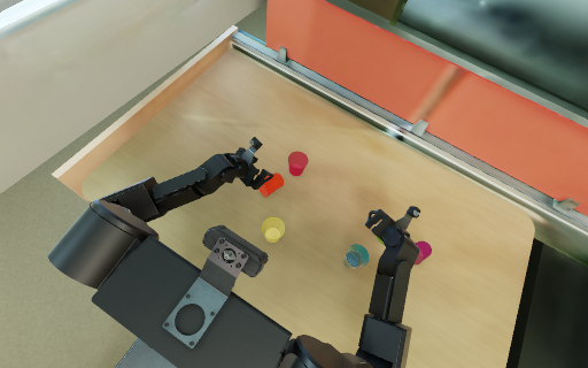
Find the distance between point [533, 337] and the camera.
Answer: It's about 112.6 cm away.
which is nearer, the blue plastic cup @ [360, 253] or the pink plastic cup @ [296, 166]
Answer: The blue plastic cup is nearer the lens.
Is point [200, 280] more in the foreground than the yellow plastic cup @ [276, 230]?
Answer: yep
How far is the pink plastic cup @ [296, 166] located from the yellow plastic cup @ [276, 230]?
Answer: About 28.2 cm apart.
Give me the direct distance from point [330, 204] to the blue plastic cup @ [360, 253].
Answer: Looks like 21.8 cm.
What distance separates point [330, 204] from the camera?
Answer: About 113.8 cm.
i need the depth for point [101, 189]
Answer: 107.0 cm from the camera.
